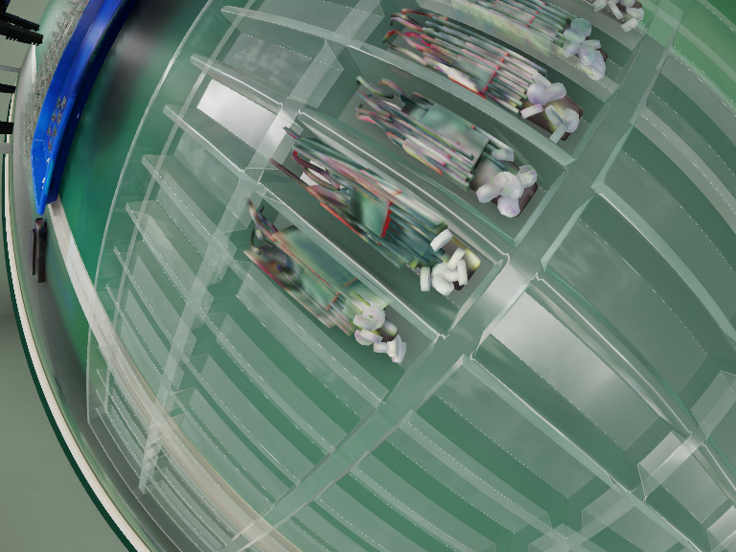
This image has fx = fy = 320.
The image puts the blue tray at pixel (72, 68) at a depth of 28.3 cm.
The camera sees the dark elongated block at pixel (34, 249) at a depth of 32.2 cm.
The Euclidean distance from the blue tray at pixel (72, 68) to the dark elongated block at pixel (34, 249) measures 30.0 cm.
